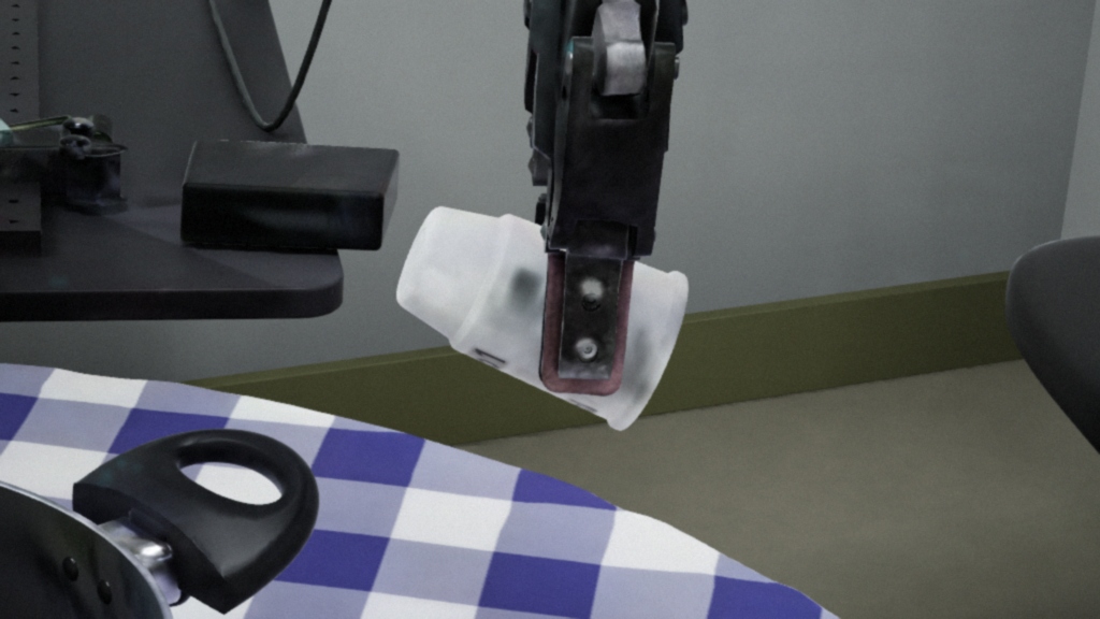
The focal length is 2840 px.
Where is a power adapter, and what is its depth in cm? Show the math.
Pixel: (263, 202)
Edge pixels: (181, 190), (396, 200)
Apparent span = √((396 − 181)² + (200 − 190)²) = 215 px
True span ≈ 10.2 cm
Distance from the camera = focal length × true span ÷ apparent span = 2840 × 10.2 ÷ 215 = 134.7 cm
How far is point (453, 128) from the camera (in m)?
2.724
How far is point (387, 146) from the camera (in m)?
2.699
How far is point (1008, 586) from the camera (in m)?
2.654
